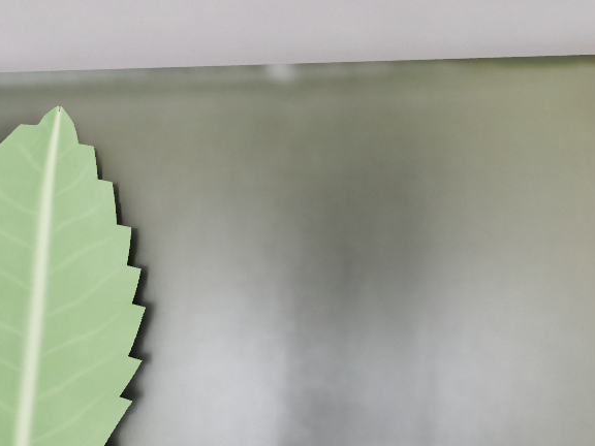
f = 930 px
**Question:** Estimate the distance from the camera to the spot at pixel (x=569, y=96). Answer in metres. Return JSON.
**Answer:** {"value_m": 0.154}

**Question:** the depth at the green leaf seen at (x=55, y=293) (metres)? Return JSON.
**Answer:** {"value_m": 0.152}

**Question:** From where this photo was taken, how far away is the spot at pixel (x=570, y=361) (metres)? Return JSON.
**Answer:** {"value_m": 0.148}

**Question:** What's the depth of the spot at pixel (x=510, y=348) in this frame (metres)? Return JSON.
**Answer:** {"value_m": 0.149}

